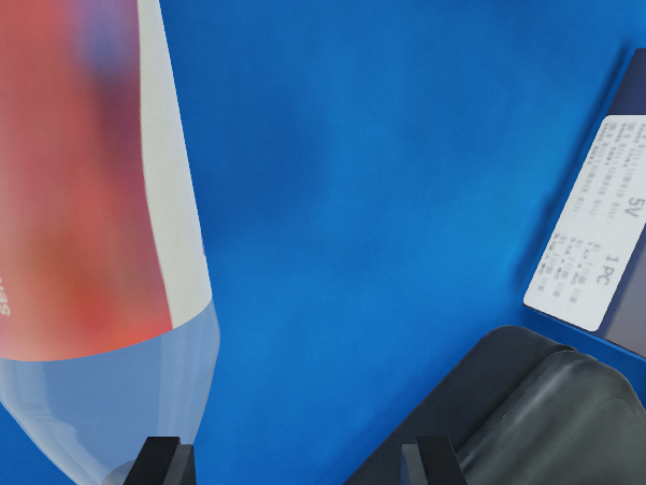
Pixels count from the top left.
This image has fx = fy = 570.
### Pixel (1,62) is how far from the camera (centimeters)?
12.8 centimeters

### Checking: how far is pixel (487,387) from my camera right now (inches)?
9.8 inches

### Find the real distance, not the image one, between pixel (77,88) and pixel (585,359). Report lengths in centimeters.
21.1 centimeters

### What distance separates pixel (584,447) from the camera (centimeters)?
22.3 centimeters

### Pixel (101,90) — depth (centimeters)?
13.6 centimeters

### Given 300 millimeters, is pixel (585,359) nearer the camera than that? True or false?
true

